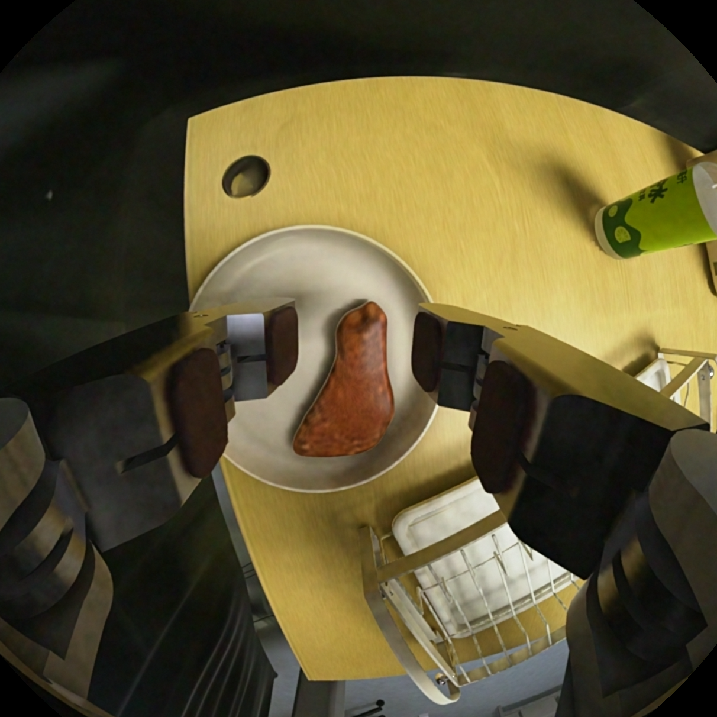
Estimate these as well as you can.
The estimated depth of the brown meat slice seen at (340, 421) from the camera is ten inches.
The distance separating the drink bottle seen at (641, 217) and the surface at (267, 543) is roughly nineteen inches.
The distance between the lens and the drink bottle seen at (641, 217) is seven inches.
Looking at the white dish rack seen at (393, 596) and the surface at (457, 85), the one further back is the surface at (457, 85).
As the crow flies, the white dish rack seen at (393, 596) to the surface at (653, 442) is ten inches.
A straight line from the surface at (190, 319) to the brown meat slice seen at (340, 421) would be seven inches long.
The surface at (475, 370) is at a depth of four inches.
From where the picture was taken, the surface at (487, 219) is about ten inches away.
